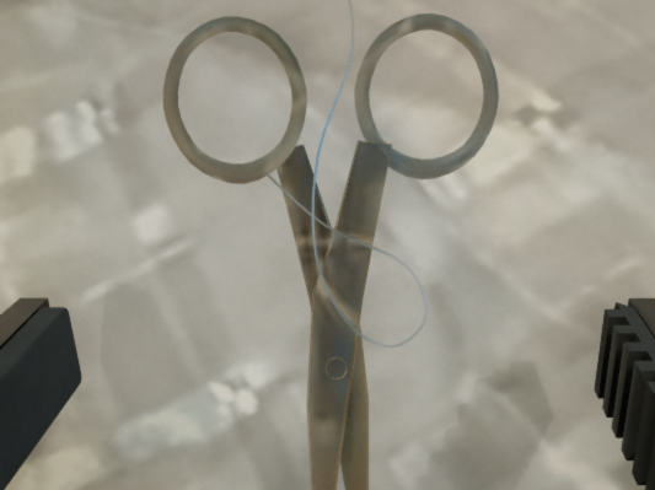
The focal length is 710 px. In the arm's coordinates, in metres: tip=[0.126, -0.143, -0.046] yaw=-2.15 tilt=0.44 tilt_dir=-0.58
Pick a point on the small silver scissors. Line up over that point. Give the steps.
Small silver scissors: pixel (347, 409)
Going straight down, the gripper lands at: (346, 333)
Gap right in the image ≈ 0.000 m
Gap up in the image ≈ -0.012 m
Image right, in the arm's axes = (cos(yaw), sin(yaw)) = (cos(-2.15), sin(-2.15)) = (-0.547, -0.837)
Image up, in the arm's axes = (-sin(yaw), cos(yaw)) = (0.837, -0.547)
Move = gap right * image right + gap up * image up = 0.000 * (-0.547, -0.837) + (-0.012) * (0.837, -0.547) = (-0.010, 0.007) m
Goal = tip + move = (0.126, -0.143) + (-0.010, 0.007) = (0.116, -0.136) m
Distance to move = sqrt((-0.010)^2 + 0.007^2) = 0.012 m
Lined up before the move (within 0.02 m)? 0.012 < 0.02, so yes
